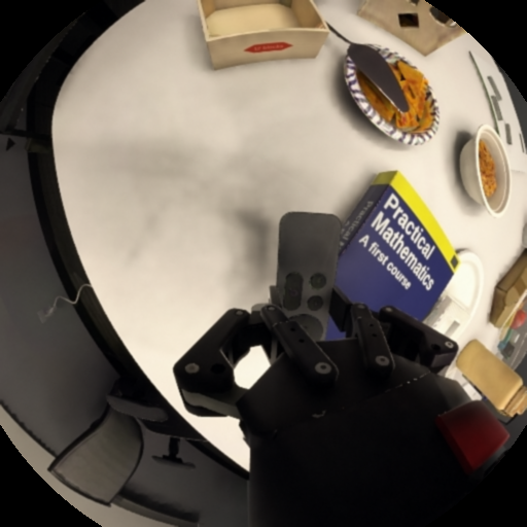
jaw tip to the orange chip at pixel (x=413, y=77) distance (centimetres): 31.9
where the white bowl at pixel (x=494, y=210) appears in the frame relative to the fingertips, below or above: above
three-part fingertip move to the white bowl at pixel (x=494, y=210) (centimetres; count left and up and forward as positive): (-35.6, 10.3, 5.2)
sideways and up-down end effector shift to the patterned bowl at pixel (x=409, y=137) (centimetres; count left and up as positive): (-14.2, 16.5)
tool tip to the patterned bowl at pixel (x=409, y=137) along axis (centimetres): 5.6
